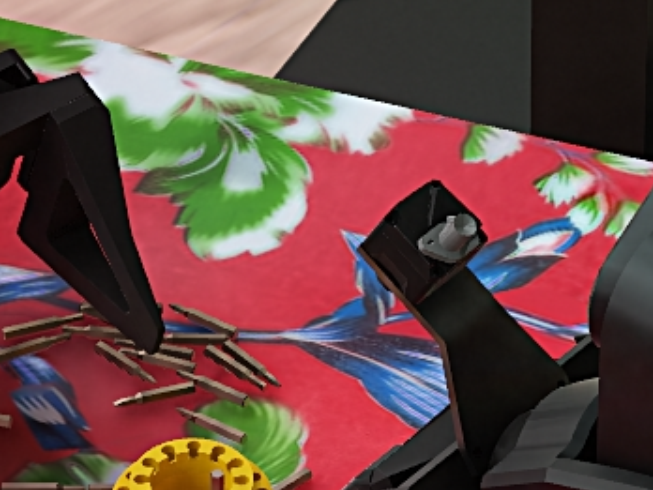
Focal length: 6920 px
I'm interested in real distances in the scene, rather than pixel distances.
Checking: how far is the spot at [479, 117] from the spot at [10, 143]? A rough figure will do.
Answer:
3 ft
Depth estimate for the spot at [479, 117], please.
(A) 23 ft
(B) 15 ft
(C) 36 ft
(D) 10 ft
Answer:
D
Distance of the spot at [488, 472] from the lens?
(A) 3 ft
(B) 7 ft
Answer:
B
What's the camera's distance to the spot at [571, 85]?
(A) 9 ft
(B) 38 ft
(C) 19 ft
(D) 80 ft
Answer:
A
